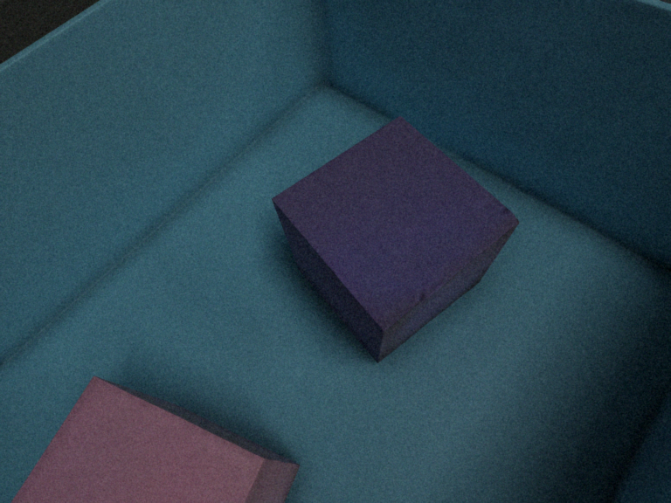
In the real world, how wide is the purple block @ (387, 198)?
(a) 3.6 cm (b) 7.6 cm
b

